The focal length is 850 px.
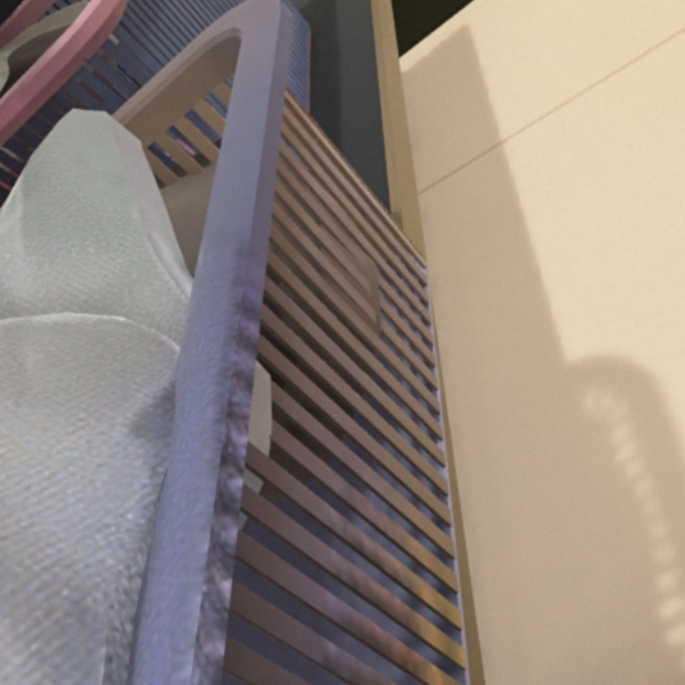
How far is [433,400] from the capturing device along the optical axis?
284mm

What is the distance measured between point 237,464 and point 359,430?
0.085m

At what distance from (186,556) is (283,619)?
0.043 meters

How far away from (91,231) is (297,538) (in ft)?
0.320

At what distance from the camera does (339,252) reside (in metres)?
0.270

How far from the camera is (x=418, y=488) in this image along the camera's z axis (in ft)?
0.802

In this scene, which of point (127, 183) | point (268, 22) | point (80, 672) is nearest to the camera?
point (80, 672)

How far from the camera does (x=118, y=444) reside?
0.503ft

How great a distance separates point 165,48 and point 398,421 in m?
0.236

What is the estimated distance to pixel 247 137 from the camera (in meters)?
0.219

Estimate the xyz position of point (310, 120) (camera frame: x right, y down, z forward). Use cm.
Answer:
(-1.1, -7.8, 29.9)

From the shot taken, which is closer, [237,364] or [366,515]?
[237,364]

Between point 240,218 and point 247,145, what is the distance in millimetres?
32

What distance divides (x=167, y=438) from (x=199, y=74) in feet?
0.648

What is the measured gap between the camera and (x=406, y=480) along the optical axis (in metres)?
0.240

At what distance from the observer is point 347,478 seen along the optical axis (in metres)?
0.299

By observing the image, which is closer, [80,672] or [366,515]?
[80,672]

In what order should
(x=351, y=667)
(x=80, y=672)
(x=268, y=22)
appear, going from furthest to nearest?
(x=268, y=22) > (x=351, y=667) > (x=80, y=672)

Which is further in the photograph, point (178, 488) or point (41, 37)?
point (41, 37)

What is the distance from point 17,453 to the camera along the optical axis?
0.481 ft

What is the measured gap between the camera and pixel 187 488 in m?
0.142

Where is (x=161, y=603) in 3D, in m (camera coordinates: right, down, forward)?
(-0.027, 0.039, 0.129)

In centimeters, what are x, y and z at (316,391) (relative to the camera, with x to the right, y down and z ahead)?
(-0.7, 1.2, 21.8)
